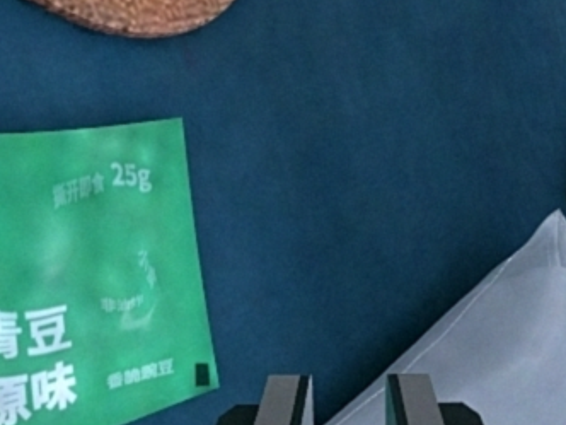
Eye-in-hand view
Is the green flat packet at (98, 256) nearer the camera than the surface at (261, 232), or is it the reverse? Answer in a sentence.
Between the green flat packet at (98, 256) and the surface at (261, 232), the one closer to the camera is the green flat packet at (98, 256).
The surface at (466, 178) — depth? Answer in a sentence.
From where the picture was taken, the surface at (466, 178) is about 45.4 centimetres away.
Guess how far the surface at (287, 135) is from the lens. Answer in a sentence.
Seen from the camera, the surface at (287, 135) lies at a depth of 36.4 centimetres.
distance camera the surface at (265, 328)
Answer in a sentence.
The z-distance from the camera to the surface at (265, 328) is 33.8 centimetres.
